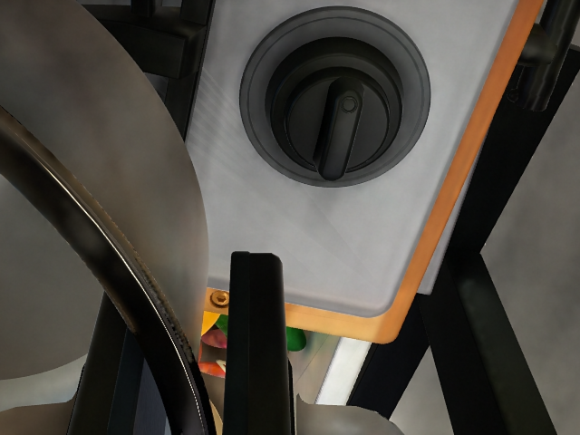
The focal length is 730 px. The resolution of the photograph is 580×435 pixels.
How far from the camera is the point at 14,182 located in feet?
0.21

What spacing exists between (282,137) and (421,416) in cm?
98.2

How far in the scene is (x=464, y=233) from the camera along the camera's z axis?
0.88 meters

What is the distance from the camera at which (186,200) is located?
10.9 cm

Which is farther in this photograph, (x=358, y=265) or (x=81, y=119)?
(x=358, y=265)

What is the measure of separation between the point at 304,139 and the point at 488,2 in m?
0.06

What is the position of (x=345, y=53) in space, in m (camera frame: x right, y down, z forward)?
(0.013, -0.039, 0.174)

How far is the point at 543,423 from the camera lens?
0.66 m

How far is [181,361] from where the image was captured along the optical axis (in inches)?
2.95

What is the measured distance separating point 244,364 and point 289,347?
0.24 meters

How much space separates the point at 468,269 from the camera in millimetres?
849

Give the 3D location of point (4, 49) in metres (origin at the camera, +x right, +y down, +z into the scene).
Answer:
(-0.031, -0.019, 0.079)

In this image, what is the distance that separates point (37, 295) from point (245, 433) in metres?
0.09

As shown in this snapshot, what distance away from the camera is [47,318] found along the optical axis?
151mm

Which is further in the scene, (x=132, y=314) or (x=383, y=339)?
(x=383, y=339)

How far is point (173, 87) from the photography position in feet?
0.58

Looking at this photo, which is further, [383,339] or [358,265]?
[383,339]
